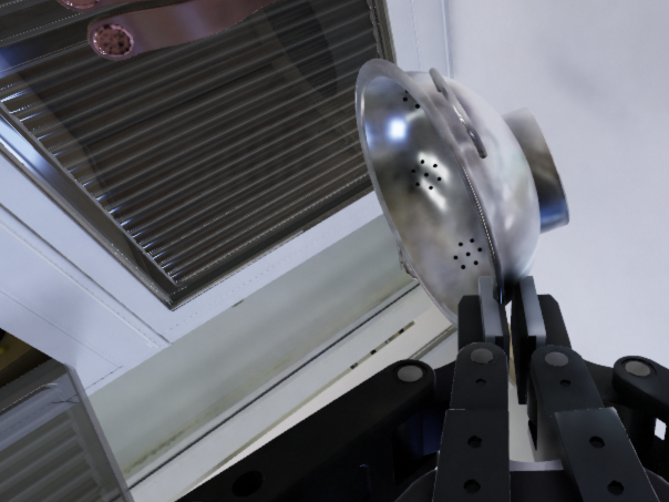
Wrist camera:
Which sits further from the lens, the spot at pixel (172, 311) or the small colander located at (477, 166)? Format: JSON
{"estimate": "spot at pixel (172, 311)"}
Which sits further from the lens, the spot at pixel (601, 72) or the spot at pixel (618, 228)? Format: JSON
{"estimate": "spot at pixel (618, 228)"}
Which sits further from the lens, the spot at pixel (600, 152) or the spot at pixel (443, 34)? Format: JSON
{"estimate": "spot at pixel (443, 34)"}
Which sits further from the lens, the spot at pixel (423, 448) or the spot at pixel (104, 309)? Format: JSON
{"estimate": "spot at pixel (104, 309)"}
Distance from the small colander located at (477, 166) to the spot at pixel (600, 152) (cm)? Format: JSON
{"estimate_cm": 17.8}
